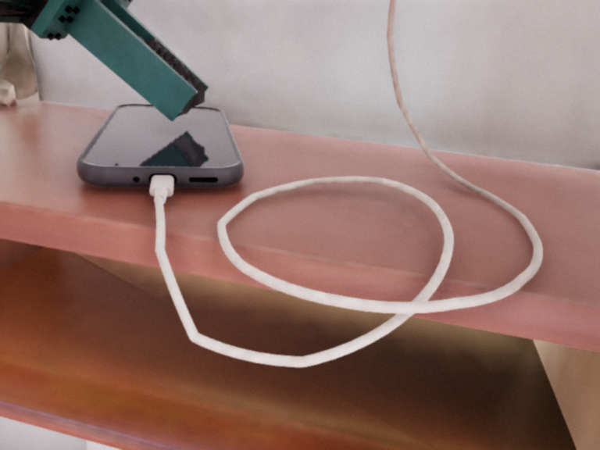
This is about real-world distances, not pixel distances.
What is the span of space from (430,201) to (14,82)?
37.9 centimetres

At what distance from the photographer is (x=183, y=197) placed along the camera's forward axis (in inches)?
8.45

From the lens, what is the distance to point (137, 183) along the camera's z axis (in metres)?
0.216

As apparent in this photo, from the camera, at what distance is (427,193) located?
252mm

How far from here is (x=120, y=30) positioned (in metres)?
0.259

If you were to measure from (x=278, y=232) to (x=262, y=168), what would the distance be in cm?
9.6

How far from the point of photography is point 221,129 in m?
0.305

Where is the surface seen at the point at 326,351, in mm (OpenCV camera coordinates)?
(8, 39, 139)

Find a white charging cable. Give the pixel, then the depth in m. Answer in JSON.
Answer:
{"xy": [465, 302], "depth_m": 0.137}

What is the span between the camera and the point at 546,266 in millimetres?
175

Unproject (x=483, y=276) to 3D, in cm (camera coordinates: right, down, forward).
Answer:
(6.5, 1.9, 16.2)

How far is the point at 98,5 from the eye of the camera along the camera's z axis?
0.253 m

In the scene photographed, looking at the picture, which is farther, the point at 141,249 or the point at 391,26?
the point at 391,26

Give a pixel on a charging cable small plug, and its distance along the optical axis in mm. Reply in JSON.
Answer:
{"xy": [157, 181], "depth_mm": 207}

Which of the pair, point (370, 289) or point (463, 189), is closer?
point (370, 289)

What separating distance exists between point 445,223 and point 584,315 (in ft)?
0.184

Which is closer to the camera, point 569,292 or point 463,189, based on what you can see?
point 569,292

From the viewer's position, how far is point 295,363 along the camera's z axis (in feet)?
0.454

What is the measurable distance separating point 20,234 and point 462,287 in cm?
18.0

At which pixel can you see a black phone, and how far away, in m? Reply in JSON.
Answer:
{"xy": [208, 153], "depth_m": 0.249}
